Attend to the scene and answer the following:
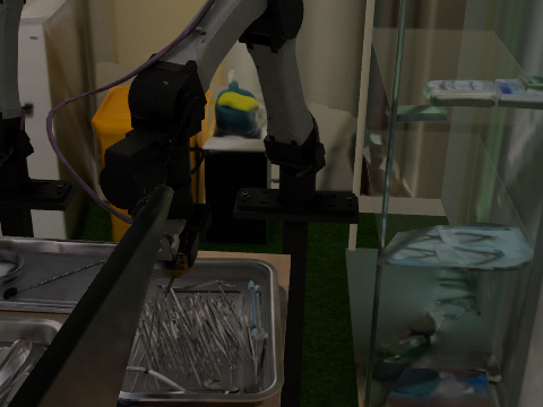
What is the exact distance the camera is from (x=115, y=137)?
2639mm

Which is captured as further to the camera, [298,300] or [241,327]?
[298,300]

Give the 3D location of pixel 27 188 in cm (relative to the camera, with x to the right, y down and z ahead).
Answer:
(-42.4, -2.7, 143.7)

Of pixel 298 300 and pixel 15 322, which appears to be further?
pixel 298 300

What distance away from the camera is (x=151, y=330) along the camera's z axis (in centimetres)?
108.2

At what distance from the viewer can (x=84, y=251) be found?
1.28 metres

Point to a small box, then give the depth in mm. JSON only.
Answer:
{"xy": [511, 97], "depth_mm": 1681}

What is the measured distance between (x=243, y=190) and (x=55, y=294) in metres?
0.40

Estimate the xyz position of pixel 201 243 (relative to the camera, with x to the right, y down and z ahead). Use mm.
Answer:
(-236, 136, 2818)

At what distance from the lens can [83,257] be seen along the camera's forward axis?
50.04 inches

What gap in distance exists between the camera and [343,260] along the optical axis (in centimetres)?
273.6

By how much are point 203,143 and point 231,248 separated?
1.204 ft

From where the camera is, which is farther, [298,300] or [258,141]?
[258,141]

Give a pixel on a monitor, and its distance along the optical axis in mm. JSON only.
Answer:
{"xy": [101, 344], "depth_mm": 608}

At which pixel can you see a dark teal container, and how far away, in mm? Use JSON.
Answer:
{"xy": [239, 114], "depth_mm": 2697}

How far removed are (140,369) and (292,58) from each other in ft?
1.64

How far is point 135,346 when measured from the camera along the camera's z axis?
42.00 inches

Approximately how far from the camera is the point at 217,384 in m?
1.01

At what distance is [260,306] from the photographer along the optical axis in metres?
1.15

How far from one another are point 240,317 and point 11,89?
1.834ft
